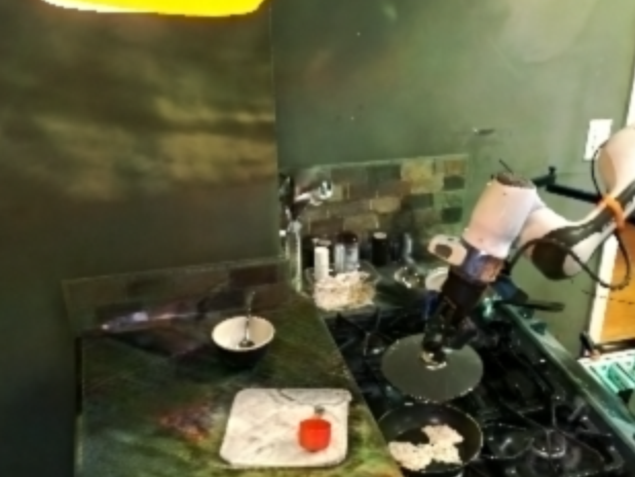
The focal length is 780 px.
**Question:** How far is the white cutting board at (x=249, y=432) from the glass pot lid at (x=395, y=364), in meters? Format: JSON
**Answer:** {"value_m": 0.30}

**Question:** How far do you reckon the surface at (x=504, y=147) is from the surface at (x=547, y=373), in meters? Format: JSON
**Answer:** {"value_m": 0.80}

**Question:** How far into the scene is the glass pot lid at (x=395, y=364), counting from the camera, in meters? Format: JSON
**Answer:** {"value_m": 1.42}

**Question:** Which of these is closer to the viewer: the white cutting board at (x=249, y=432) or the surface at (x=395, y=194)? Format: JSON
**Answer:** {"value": "white cutting board at (x=249, y=432)"}

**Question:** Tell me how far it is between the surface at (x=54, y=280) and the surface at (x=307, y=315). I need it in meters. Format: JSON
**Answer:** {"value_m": 0.49}

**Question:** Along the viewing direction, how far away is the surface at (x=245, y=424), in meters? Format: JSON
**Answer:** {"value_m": 1.32}

